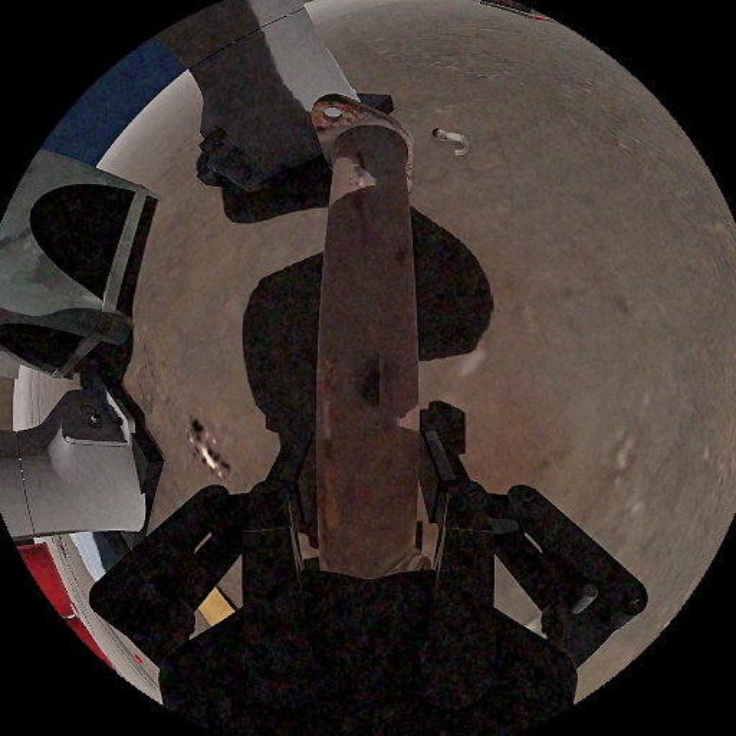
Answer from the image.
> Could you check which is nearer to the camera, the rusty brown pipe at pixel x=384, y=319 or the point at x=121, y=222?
The rusty brown pipe at pixel x=384, y=319
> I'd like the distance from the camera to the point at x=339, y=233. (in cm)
10.6 cm
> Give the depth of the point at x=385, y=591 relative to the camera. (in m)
0.045 m
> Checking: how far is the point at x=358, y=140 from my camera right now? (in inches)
4.4 in
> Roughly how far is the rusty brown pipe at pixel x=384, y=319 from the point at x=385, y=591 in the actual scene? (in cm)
8.4 cm
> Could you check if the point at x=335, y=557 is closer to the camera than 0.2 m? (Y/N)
Y
